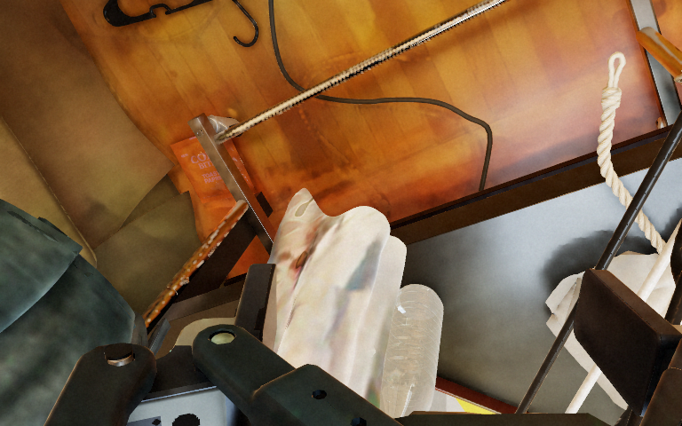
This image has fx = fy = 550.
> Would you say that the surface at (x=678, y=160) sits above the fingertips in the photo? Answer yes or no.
Yes.
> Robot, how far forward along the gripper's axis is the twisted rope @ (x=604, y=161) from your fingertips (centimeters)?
About 33.4 cm.
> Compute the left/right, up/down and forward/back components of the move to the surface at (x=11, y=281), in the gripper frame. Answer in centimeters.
25.2 cm left; 10.2 cm down; 20.3 cm forward.
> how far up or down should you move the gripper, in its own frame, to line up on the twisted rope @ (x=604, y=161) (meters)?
0.051 m down.
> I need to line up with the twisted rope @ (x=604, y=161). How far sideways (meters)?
0.223 m right.
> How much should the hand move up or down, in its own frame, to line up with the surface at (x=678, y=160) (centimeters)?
4.9 cm down.
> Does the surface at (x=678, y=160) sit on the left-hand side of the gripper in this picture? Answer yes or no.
No.
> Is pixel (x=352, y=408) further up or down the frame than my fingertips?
Down.
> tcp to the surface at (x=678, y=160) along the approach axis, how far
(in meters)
About 0.326 m.
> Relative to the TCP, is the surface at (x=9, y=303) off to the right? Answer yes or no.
No.
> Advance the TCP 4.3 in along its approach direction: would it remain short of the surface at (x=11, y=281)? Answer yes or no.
Yes.
